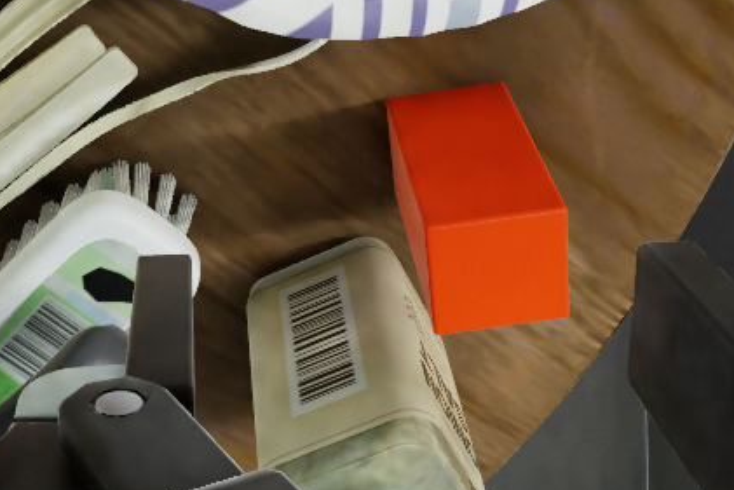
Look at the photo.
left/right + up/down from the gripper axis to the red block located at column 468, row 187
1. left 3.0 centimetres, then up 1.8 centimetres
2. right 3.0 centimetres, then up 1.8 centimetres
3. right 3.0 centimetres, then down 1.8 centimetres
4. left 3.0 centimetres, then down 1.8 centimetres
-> 3
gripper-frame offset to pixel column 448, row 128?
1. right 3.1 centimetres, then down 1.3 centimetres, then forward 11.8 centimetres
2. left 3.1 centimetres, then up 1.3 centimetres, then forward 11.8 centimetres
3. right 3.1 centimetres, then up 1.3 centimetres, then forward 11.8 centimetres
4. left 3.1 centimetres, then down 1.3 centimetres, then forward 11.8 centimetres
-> 1
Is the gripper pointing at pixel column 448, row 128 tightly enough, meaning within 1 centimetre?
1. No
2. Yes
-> 1
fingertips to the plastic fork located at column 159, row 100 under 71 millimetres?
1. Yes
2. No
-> 2
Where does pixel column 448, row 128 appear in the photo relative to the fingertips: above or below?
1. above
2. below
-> 1
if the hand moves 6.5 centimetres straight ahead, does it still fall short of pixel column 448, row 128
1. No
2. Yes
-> 2
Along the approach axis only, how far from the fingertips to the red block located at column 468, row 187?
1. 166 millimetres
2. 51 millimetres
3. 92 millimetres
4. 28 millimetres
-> 3
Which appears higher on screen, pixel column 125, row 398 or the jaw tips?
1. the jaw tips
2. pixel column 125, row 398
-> 1
